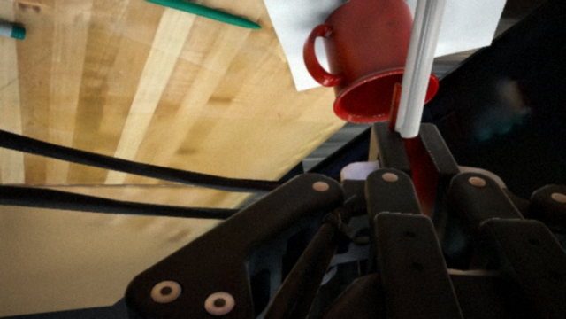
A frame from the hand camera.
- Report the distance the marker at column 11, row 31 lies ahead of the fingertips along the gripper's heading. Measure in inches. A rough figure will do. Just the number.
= 8
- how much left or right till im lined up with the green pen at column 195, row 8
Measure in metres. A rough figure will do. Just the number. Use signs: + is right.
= -0.12
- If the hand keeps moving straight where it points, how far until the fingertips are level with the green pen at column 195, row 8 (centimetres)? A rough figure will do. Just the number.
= 22
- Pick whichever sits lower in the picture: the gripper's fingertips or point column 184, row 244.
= point column 184, row 244
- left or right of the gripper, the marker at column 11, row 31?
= left
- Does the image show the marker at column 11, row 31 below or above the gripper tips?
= above
